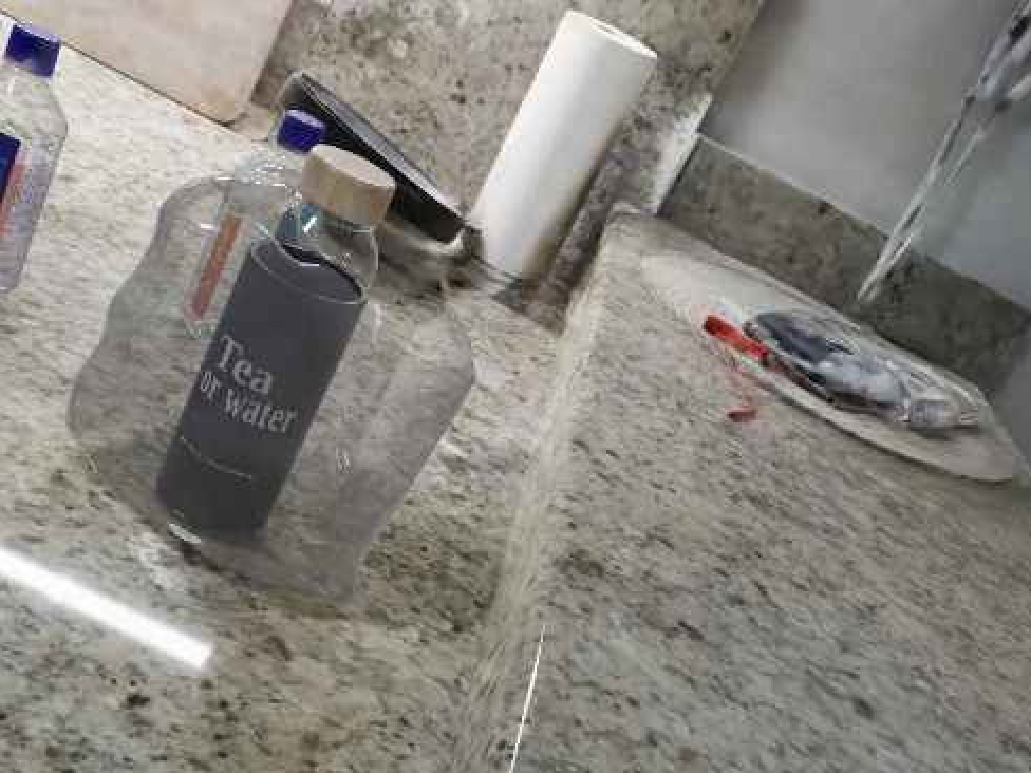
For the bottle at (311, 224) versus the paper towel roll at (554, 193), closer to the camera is the bottle.
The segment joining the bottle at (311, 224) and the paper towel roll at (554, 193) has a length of 75.6 cm.
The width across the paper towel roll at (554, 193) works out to 10.6 cm.
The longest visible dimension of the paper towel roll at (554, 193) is 27.5 cm.
